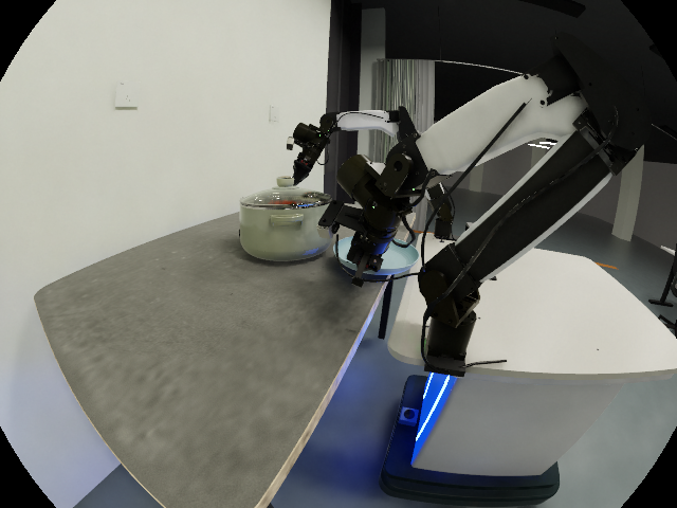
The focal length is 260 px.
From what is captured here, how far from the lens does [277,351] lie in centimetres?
32.5

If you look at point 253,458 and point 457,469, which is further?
point 457,469

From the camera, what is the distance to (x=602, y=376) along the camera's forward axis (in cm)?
21.7

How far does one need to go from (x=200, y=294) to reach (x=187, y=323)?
0.311 ft

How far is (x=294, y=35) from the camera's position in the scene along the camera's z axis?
119.8cm

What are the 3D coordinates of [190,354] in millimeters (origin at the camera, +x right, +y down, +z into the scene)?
(-200, 136, 298)

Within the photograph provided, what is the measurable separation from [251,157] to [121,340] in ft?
3.507

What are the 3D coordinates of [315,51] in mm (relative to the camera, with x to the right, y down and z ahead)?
(-162, -1440, 1467)

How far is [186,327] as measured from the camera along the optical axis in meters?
0.350

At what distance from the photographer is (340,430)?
35.44 inches

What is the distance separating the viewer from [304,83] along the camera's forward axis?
1.444m

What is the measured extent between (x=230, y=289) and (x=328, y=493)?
78.6 centimetres

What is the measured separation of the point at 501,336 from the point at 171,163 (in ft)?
3.433

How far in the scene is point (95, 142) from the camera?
46.5 cm

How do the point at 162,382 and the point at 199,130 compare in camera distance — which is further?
the point at 199,130

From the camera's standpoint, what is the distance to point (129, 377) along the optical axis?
0.763ft
